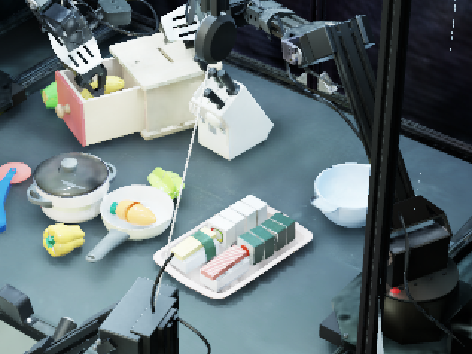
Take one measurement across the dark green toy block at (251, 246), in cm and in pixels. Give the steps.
True size ≈ 4.9 cm
Edges: (242, 233), (261, 260)
Size in the image = √((261 - 242)² + (260 - 233)²) = 33 px
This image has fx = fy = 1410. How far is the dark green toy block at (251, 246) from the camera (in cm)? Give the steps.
Distance = focal length · true size / size in the image = 1410 · 4.9 / 33 = 209.4 cm
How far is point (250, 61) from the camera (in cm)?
257.0
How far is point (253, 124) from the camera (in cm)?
234.5
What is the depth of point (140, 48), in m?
2.44
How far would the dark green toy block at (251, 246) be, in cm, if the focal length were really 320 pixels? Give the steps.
Distance = focal length · true size / size in the image = 320 · 4.9 / 33 = 47.5 cm
